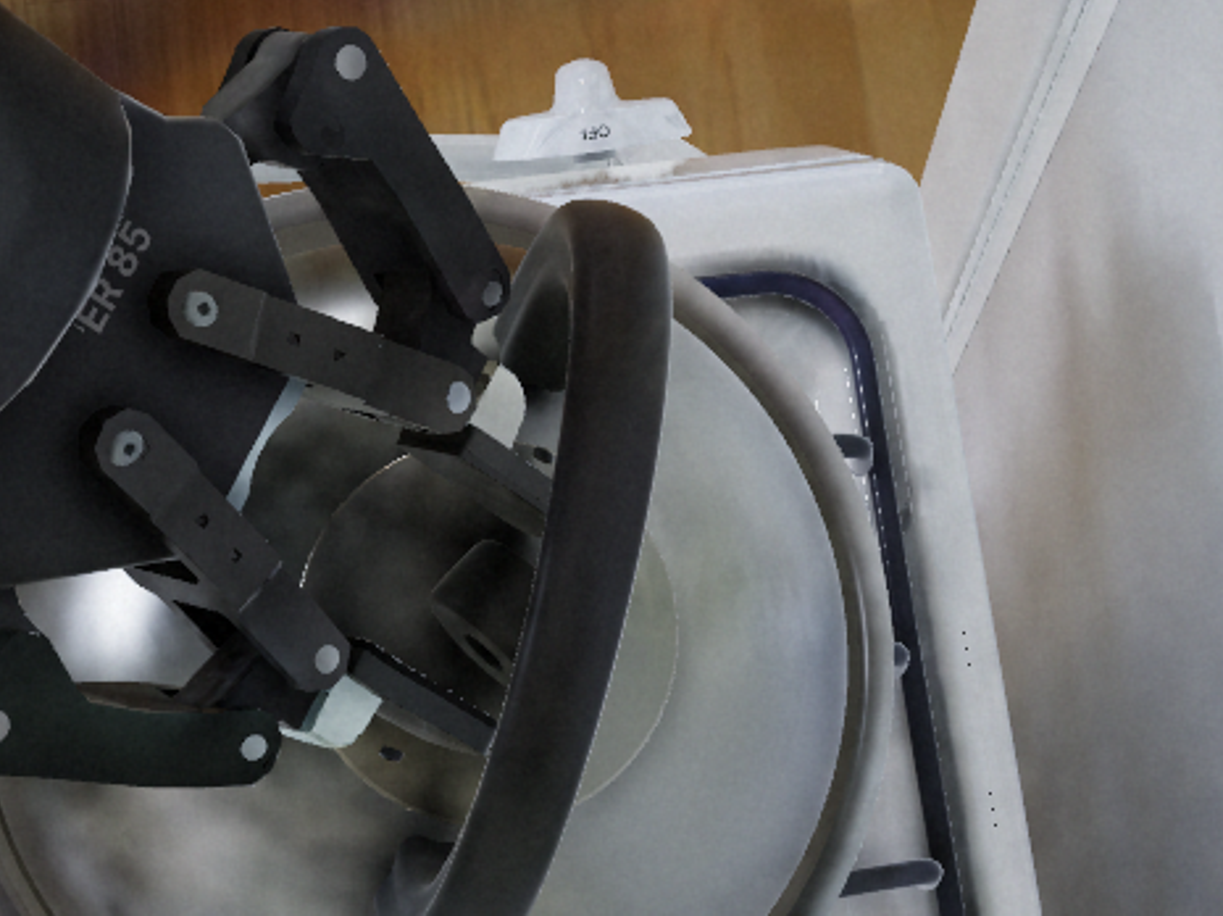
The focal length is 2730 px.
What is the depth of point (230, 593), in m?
0.444
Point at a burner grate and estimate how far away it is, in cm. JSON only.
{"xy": [890, 548], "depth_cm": 74.8}
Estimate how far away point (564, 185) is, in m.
0.819
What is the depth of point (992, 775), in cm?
73.7
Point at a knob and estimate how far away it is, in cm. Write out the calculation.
Position in the image: (564, 130)
Edges: (593, 61), (593, 160)
Span in the image = 160 − 61 = 99 px
Actual span ≈ 3.0 cm
Distance from the camera = focal length × actual span ÷ span in the image = 2730 × 3.0 ÷ 99 = 82.7 cm
